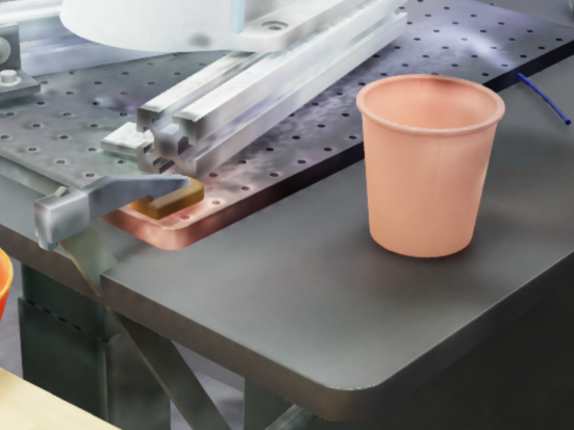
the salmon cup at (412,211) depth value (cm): 73.3
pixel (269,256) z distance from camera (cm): 74.8
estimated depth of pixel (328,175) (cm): 84.0
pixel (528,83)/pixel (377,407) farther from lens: pixel (528,83)
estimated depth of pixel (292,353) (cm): 66.2
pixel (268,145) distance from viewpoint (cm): 84.9
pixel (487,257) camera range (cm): 75.3
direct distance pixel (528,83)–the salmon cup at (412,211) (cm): 27.3
